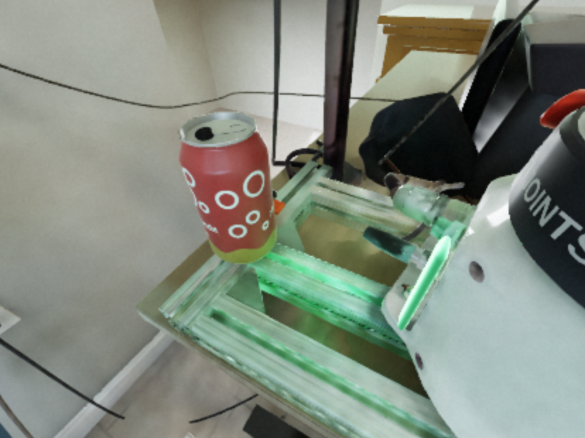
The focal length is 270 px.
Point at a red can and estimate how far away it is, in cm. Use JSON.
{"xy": [214, 177], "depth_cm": 17.5}
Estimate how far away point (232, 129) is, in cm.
18.8
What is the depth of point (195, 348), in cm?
23.8
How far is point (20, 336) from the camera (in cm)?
61.2
